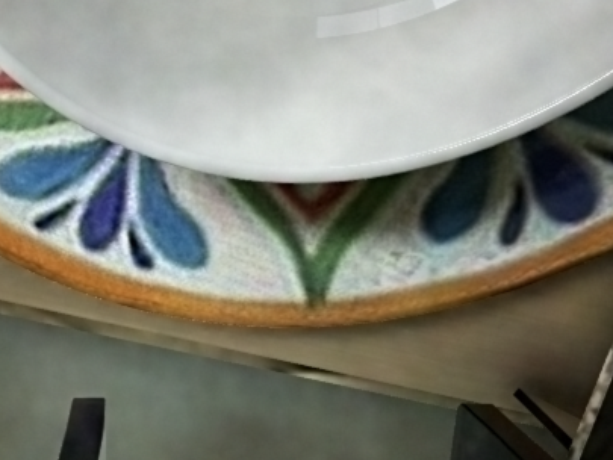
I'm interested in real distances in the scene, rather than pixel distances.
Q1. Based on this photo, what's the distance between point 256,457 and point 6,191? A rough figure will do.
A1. Roughly 11 centimetres.

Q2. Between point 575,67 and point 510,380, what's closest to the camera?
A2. Point 575,67, it seems.

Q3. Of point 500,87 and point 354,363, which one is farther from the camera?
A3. Point 354,363, it's more distant.

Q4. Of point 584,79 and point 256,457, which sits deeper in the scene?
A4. Point 256,457 is further.

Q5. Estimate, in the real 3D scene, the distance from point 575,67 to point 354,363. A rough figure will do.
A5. My estimate is 13 centimetres.

